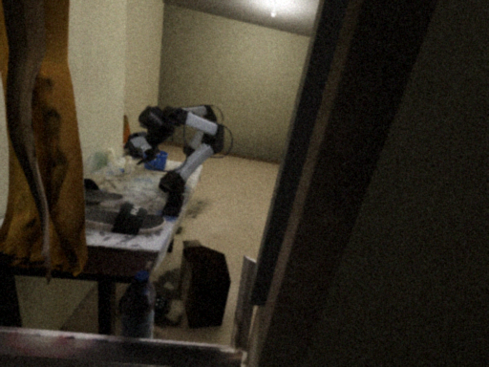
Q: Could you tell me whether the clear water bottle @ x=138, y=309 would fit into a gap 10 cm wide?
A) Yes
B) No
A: A
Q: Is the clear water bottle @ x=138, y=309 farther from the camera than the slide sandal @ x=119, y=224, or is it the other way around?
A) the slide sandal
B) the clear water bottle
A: A
